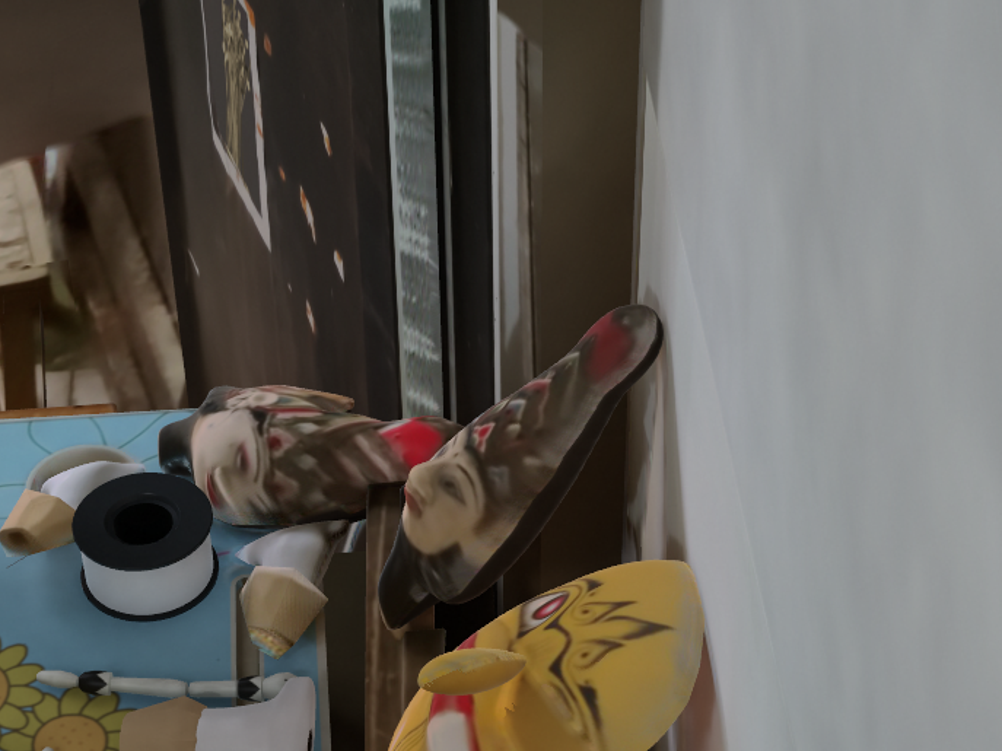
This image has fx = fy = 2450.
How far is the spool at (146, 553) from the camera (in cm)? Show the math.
Physical size: about 9.6 cm
Edge pixels: (134, 474), (158, 621)
Size in the image = sqrt((158 - 134)^2 + (621 - 474)^2) = 149 px
Depth = focal length * physical size / size in the image = 2450 * 9.6 / 149 = 157.9 cm
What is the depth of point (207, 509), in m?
1.500
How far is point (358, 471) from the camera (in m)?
1.511
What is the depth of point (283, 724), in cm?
137.7
